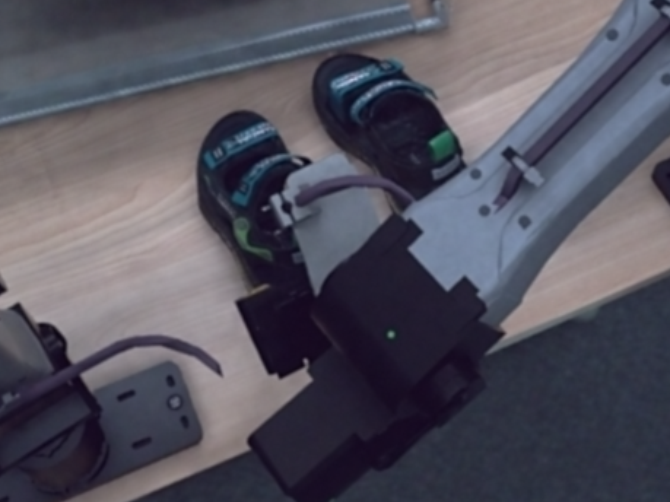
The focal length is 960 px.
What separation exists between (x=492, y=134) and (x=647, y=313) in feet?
2.336

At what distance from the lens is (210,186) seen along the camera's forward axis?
2.567ft

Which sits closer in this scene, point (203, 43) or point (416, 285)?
point (416, 285)

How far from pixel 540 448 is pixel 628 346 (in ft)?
0.682

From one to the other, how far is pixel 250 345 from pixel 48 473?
0.595ft

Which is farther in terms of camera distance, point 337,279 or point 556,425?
point 556,425

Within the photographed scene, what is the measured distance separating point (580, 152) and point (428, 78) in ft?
1.518

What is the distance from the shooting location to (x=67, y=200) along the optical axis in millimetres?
826

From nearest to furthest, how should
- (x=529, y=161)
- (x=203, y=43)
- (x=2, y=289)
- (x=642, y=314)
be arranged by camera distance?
1. (x=2, y=289)
2. (x=529, y=161)
3. (x=203, y=43)
4. (x=642, y=314)

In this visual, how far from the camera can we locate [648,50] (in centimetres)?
41.4

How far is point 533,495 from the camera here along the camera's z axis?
1324 mm

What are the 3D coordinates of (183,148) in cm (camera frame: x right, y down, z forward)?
(-13.5, -9.1, 84.8)

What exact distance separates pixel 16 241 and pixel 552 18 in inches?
20.75

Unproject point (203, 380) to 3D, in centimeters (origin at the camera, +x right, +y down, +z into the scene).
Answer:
(-10.2, 10.0, 74.7)

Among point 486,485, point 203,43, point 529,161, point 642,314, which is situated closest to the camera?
point 529,161

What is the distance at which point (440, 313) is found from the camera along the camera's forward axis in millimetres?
439

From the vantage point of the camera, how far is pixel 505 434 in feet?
4.478

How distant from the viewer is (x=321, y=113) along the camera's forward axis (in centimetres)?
83.2

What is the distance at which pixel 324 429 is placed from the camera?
1.638 ft

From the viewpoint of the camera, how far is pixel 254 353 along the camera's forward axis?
756 mm

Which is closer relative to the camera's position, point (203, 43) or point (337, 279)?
point (337, 279)

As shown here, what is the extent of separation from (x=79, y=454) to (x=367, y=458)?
0.246 m

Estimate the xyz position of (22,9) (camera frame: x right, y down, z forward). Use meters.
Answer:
(-0.306, -0.236, 0.925)
